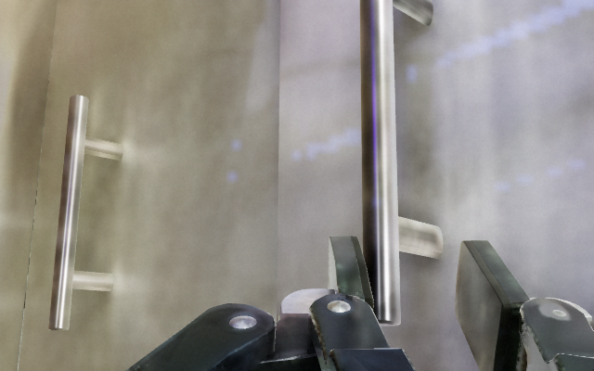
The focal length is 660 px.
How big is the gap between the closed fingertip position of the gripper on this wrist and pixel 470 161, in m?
0.044

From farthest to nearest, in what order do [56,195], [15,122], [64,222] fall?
[15,122], [56,195], [64,222]

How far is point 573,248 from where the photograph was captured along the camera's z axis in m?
0.164

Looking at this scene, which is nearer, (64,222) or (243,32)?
(243,32)

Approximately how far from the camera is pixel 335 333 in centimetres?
11.2

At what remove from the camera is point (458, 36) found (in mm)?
204

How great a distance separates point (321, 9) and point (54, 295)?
212 mm

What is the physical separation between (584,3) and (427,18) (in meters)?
0.050

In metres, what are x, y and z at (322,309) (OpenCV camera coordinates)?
(0.005, 0.023, 0.121)

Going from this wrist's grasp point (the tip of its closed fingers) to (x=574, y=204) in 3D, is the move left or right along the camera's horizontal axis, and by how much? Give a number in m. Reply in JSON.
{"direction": "right", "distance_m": 0.042}

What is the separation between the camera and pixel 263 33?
29.8cm

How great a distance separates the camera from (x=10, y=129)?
0.586 meters

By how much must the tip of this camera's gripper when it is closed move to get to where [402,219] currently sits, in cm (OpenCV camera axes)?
(0.2, -1.3, 1.3)

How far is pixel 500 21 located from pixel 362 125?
5.4 centimetres

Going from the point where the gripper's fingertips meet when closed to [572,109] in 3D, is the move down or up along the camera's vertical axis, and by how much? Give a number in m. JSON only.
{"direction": "up", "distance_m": 0.042}

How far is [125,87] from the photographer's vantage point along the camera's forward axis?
40.7 cm

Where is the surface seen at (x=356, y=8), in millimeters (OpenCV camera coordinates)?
(22, -65, 242)

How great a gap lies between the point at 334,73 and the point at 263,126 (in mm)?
51

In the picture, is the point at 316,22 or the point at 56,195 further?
the point at 56,195

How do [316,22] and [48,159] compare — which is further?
[48,159]

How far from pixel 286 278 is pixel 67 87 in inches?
12.39

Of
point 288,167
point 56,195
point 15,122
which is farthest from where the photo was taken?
point 15,122

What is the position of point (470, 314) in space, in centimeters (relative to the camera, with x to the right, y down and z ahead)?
(4.1, 3.1, 15.6)

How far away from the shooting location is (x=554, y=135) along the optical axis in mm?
173

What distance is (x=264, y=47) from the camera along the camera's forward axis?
0.294m

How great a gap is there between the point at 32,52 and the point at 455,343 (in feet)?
1.649

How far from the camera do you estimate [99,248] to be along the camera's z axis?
39.7cm
